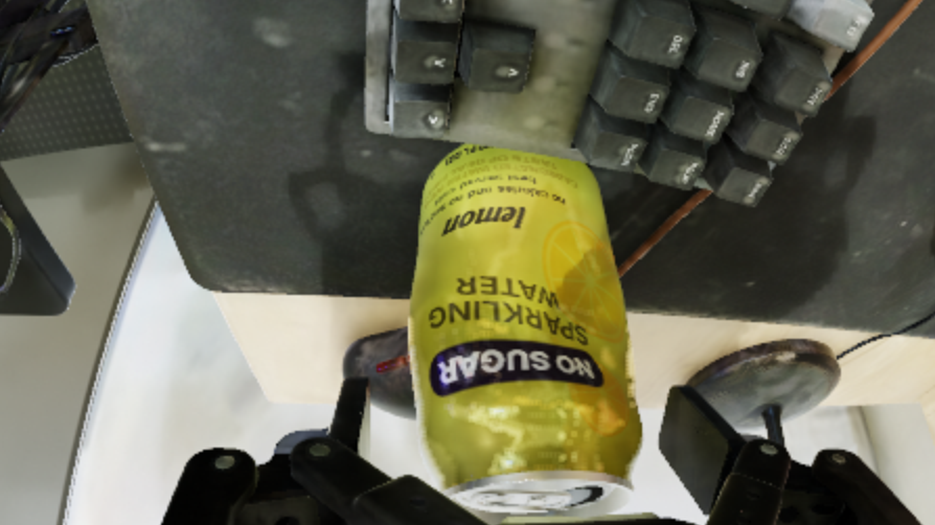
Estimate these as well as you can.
[INFO] jaw tip to the spot at (785, 239) distance (mm): 162
[INFO] the spot at (854, 237) depth value (mm): 220
[INFO] tool tip to the spot at (469, 222) along axis (mm): 7
